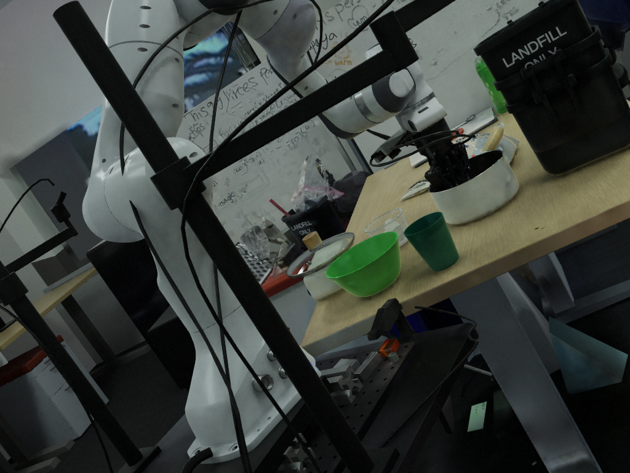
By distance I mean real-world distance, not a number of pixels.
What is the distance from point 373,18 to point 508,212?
29.53 inches

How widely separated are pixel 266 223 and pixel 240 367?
174.6cm

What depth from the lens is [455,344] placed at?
94.4 centimetres

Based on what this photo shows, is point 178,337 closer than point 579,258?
No

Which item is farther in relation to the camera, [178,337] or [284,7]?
[178,337]

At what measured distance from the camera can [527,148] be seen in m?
1.539

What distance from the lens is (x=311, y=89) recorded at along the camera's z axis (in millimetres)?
1241

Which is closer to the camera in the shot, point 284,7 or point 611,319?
point 284,7

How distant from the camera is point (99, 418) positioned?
1.139 metres

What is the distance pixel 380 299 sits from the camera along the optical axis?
1.198 m

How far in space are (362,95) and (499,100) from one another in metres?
0.904

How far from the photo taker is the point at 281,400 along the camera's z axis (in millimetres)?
893

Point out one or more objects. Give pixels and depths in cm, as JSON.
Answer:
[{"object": "dark green cup", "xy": [421, 233], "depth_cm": 112.7}, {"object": "landfill bin", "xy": [320, 217], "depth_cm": 239.0}, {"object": "white pot", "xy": [493, 192], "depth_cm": 126.4}, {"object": "green bowl", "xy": [362, 275], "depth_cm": 119.0}]

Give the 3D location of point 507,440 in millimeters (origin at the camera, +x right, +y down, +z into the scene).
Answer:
(540, 569, 1864)

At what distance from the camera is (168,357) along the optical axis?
2.854 metres

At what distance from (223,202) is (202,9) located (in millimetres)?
1960

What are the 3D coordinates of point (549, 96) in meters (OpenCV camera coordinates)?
(0.414, -0.248, 1.179)

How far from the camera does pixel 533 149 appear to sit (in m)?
1.248
